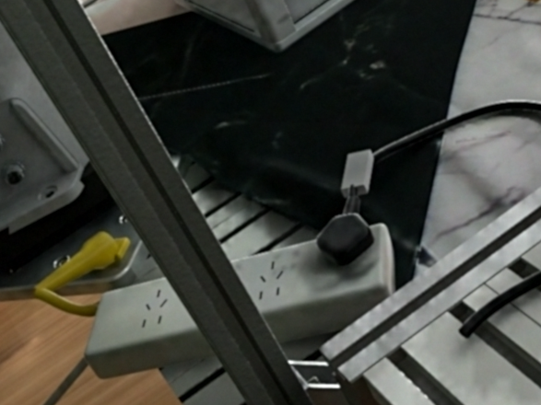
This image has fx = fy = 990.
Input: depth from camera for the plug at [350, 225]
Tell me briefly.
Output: Maybe 63.1 centimeters.
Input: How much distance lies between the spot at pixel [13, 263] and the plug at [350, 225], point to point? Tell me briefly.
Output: Looks like 30.6 centimeters.
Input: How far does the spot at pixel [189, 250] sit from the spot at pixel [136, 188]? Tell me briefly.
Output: Looks like 5.2 centimeters.
